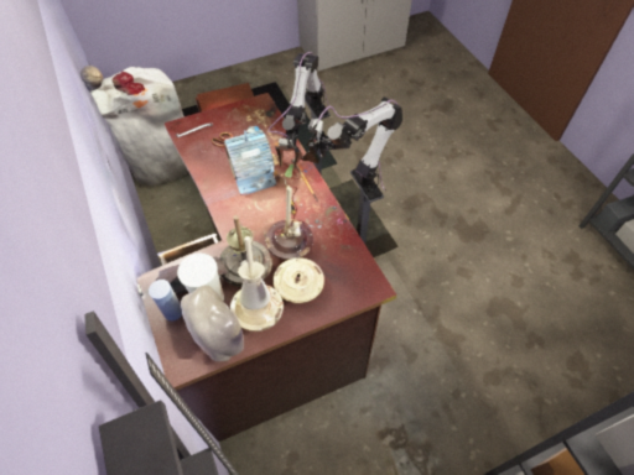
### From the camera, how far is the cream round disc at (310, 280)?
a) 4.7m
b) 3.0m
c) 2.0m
c

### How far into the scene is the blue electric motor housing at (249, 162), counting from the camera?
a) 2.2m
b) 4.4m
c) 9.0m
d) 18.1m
a

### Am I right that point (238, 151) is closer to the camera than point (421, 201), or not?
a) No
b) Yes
b

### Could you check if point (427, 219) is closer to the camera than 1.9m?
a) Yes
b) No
b

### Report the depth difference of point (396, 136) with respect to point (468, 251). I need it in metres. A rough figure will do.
0.6m

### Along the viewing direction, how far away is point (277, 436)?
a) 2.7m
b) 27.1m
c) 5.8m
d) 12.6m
a

